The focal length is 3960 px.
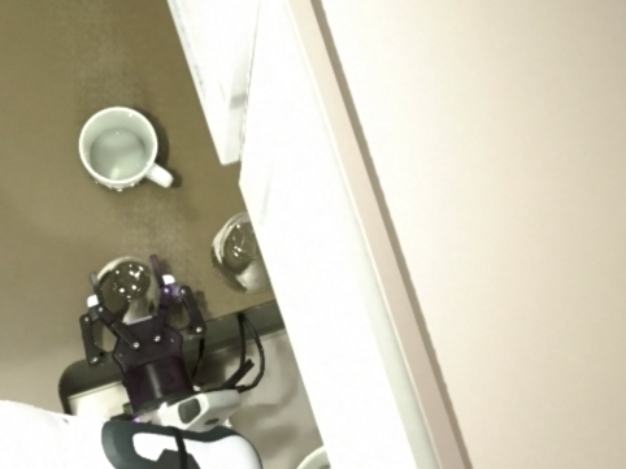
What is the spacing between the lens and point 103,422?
13.721 feet

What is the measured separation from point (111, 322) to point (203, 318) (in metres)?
0.105

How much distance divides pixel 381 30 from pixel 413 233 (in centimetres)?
17.0

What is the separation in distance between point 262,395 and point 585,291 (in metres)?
1.548

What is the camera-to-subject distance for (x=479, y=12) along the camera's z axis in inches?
127.62

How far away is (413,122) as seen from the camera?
3222mm

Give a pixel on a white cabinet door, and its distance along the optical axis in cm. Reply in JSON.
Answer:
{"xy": [324, 230], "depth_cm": 337.1}

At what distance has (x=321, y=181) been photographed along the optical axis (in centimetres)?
321.7

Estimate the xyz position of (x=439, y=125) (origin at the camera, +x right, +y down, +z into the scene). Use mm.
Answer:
(103, -89, 3222)

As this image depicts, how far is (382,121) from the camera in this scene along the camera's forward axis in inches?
126.81

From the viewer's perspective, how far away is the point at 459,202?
126.43 inches

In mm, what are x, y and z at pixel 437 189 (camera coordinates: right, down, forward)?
(101, -37, 3213)

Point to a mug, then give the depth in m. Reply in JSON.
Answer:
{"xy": [121, 165], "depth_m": 4.505}

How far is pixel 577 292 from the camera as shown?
3202mm

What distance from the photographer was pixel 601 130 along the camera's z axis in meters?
3.227
